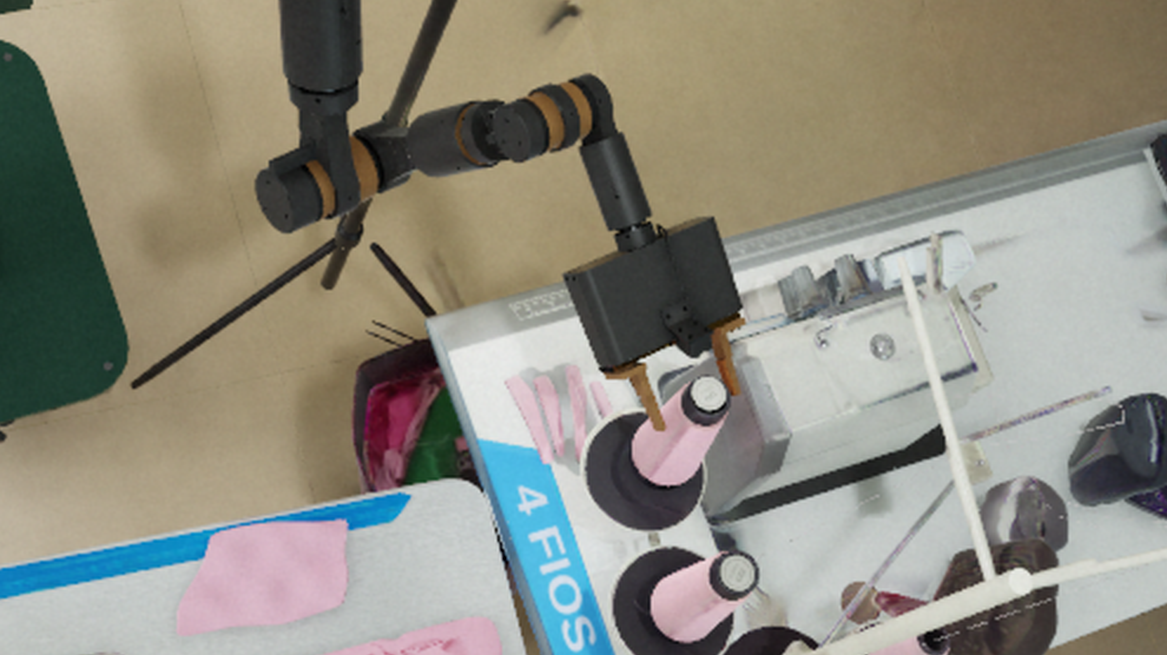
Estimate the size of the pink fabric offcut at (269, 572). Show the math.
Real span ≈ 14.9 cm
Edge pixels: (191, 583), (346, 563)
Span in pixels = √((346 − 191)² + (583 − 563)²) = 156 px
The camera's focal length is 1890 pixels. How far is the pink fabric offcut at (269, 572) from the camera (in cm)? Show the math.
Depth = focal length × real span ÷ span in pixels = 1890 × 14.9 ÷ 156 = 180.5 cm
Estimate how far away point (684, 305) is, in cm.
165.9
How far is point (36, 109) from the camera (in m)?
2.419
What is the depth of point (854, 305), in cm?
184.5
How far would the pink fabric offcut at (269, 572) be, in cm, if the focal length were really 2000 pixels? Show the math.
Depth = focal length × real span ÷ span in pixels = 2000 × 14.9 ÷ 156 = 191.0 cm
